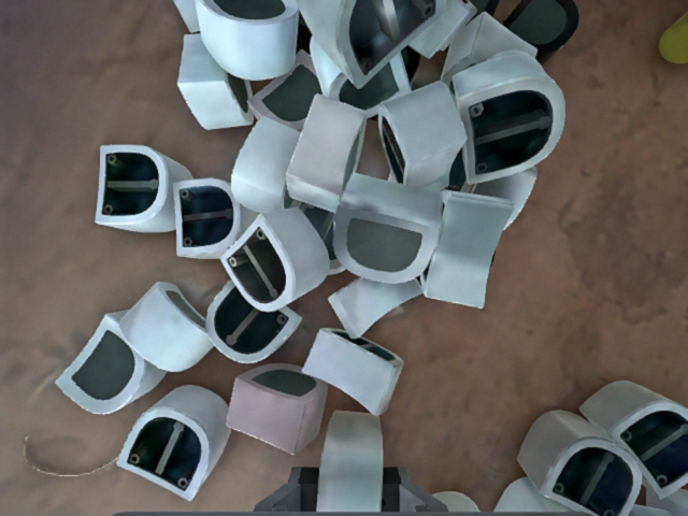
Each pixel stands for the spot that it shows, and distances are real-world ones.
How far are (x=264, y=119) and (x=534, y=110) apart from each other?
13.0 centimetres

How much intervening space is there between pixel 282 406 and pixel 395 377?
0.059 m

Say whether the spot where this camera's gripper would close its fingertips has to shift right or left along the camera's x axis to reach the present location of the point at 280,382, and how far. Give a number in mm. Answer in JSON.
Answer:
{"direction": "left", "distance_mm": 39}

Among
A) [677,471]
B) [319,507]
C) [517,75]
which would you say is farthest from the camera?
[677,471]

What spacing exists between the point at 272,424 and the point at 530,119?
189 mm

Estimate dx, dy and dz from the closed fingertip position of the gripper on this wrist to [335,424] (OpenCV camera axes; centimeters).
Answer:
(-0.7, -2.9, 0.2)

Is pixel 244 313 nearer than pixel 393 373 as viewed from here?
No

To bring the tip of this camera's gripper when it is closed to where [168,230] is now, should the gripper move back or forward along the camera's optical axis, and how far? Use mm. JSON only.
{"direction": "forward", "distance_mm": 34}

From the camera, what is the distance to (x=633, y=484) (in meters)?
0.175

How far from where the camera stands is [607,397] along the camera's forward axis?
198 millimetres

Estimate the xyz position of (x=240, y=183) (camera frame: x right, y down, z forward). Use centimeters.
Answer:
(-5.3, -3.8, 17.0)

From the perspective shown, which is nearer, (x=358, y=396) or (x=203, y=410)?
(x=358, y=396)

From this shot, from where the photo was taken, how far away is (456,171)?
19.8 centimetres

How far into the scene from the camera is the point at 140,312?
173 millimetres

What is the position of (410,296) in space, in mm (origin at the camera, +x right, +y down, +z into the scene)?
(35, 20, 177)

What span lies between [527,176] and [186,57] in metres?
0.197

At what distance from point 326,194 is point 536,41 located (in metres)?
0.163

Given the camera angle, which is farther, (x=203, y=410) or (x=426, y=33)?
(x=203, y=410)

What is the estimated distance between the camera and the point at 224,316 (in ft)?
0.628

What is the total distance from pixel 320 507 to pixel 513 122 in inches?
7.91

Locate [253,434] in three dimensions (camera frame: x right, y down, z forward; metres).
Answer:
(-0.047, 0.091, 0.170)

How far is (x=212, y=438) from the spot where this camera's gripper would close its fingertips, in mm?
77

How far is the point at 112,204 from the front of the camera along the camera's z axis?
0.631ft

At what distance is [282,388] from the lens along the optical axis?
0.181m

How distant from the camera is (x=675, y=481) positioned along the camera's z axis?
0.177 metres

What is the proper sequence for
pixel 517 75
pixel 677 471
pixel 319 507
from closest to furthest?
pixel 517 75 < pixel 319 507 < pixel 677 471

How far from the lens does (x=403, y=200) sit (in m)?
0.149
